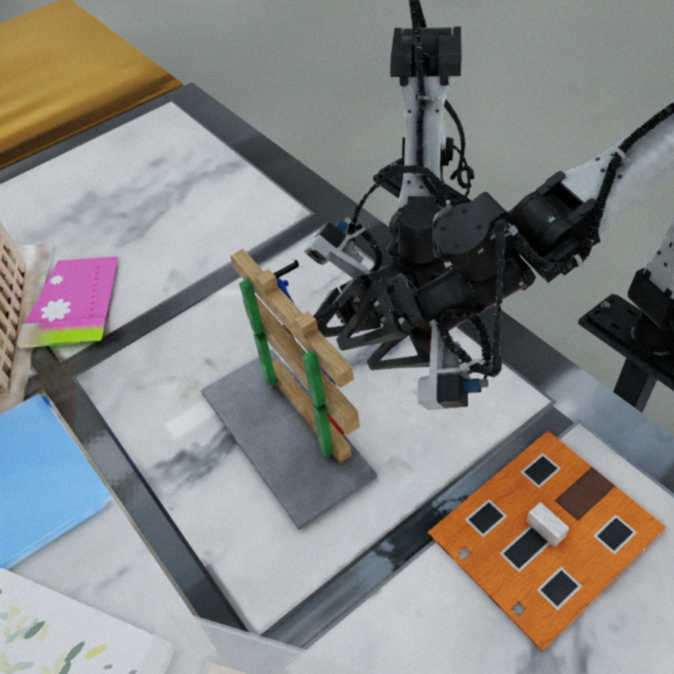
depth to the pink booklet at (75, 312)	1.21 m
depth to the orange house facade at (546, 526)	0.87 m
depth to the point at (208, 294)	1.22 m
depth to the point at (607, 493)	0.92 m
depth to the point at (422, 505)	0.94 m
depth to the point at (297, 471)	0.98 m
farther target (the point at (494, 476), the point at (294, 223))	the point at (294, 223)
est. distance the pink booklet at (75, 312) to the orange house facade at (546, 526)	0.83 m
